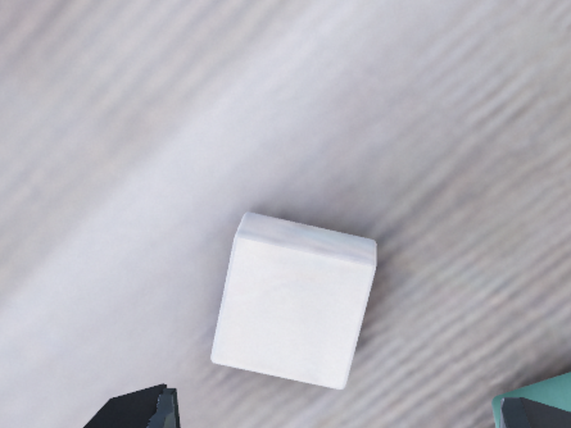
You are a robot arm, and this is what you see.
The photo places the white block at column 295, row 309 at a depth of 191 mm.
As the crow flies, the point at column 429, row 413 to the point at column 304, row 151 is 69 mm.
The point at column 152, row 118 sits 197 mm from the camera.
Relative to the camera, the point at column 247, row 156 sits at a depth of 198 mm.
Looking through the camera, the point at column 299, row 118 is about 194 mm away.
